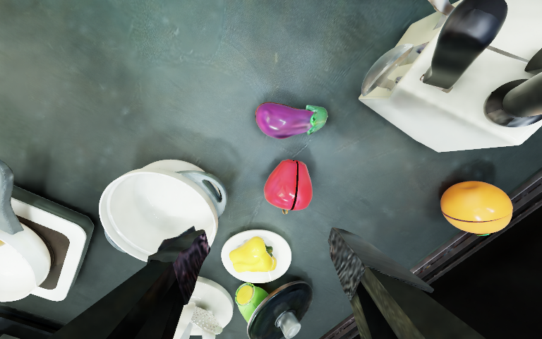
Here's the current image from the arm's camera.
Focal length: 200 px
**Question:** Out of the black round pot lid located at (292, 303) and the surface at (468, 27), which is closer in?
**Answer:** The surface at (468, 27)

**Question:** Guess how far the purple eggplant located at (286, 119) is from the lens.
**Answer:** 189 mm

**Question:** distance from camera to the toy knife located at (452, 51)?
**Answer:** 75 mm

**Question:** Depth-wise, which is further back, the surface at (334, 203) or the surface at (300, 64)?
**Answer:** The surface at (334, 203)

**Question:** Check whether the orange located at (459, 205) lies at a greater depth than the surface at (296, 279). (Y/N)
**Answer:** N

